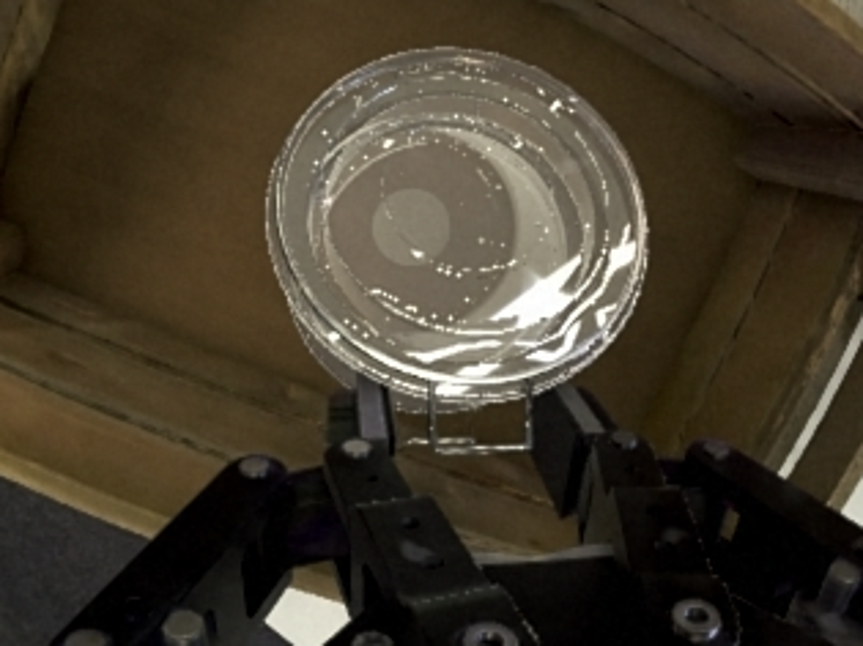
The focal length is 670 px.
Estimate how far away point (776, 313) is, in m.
0.24
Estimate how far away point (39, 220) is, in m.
0.29
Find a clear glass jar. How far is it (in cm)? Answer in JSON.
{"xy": [480, 272], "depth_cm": 14.6}
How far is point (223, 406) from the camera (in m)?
0.26
